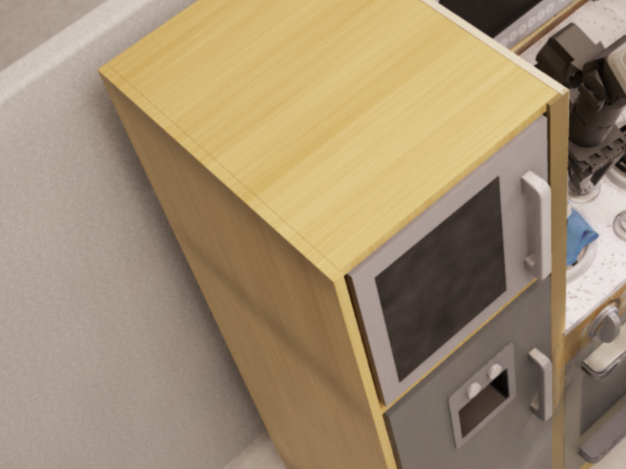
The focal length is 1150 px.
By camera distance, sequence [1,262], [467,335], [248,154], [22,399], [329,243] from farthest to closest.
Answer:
[22,399], [1,262], [467,335], [248,154], [329,243]

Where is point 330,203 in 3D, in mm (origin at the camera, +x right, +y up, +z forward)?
(16, 29, 1059)

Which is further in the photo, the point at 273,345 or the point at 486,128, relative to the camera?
the point at 273,345

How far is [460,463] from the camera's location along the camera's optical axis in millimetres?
1477

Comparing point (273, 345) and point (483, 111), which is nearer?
point (483, 111)

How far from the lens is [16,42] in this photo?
285.6cm

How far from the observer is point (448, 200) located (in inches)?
41.67

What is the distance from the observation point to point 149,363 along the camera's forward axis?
1721mm

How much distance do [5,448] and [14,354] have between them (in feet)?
0.585

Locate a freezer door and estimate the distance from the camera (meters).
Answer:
[459, 248], 1.127 meters

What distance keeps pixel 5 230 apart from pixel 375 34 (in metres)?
0.514

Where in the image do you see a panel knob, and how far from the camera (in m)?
(611, 328), 1.497 m

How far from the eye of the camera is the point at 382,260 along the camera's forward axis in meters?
1.042

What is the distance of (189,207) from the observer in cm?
128.4

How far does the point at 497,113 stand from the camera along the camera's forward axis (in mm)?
1086

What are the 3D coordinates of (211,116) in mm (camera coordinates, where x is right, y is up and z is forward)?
(-101, 117, 1147)

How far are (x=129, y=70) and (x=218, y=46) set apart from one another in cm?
9.6

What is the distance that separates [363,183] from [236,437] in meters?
1.055

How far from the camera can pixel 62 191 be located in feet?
4.589
